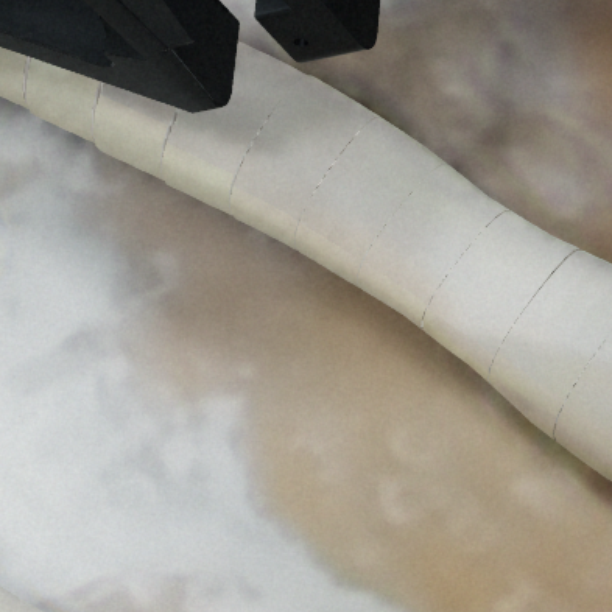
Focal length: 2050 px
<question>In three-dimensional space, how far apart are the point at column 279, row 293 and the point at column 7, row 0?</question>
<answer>Around 3.0 inches.</answer>
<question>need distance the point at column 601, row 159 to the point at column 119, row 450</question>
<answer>Around 4.3 inches.</answer>
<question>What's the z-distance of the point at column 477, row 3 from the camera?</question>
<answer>Around 16.4 inches.</answer>
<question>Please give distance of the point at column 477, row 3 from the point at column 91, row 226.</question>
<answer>Around 3.6 inches.</answer>
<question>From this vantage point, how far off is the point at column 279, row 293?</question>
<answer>Around 15.5 inches.</answer>
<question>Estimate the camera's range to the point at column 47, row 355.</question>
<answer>Around 15.5 inches.</answer>
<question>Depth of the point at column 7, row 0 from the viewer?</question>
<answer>Around 14.5 inches.</answer>
